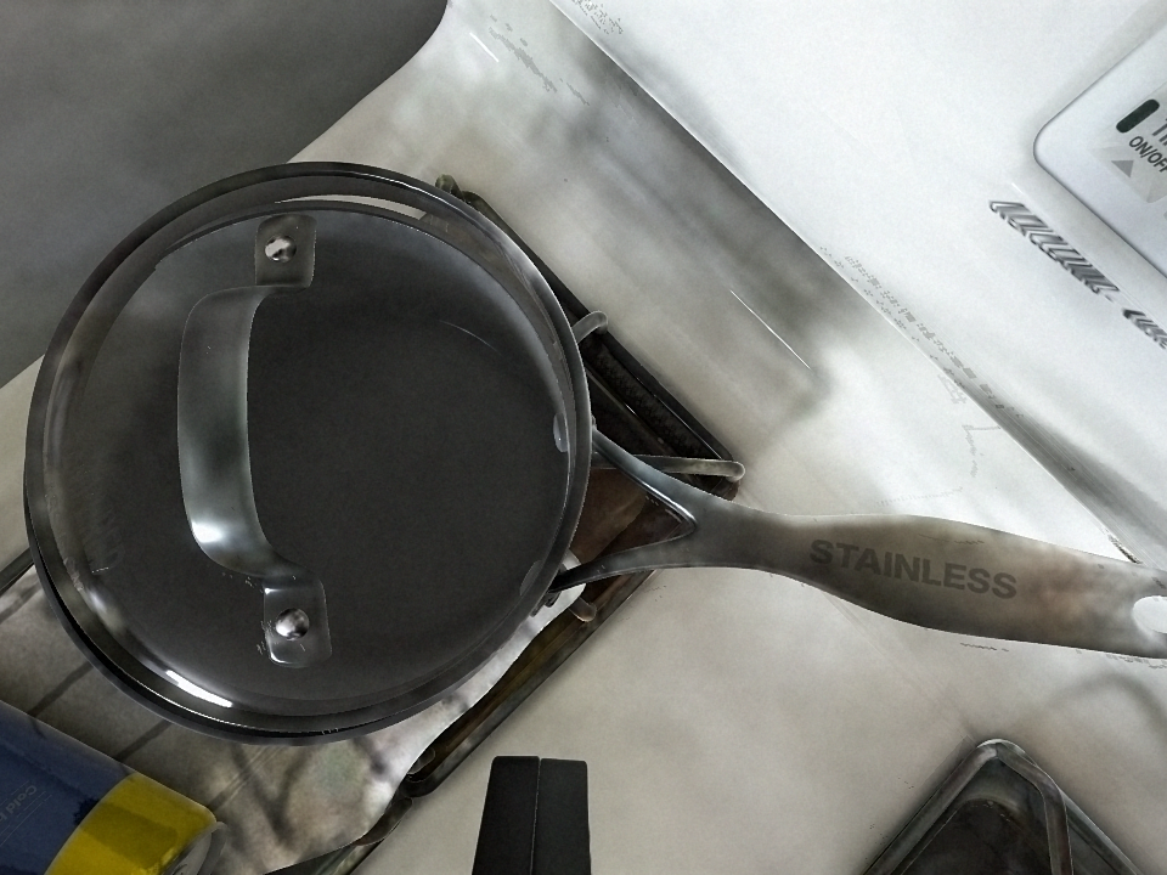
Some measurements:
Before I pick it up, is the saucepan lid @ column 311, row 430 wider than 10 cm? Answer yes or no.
yes
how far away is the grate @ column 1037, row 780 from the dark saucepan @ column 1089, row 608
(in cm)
about 17.5 cm
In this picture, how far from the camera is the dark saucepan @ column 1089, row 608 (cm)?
about 13.8 cm
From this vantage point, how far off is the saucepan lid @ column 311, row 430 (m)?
about 0.155 m
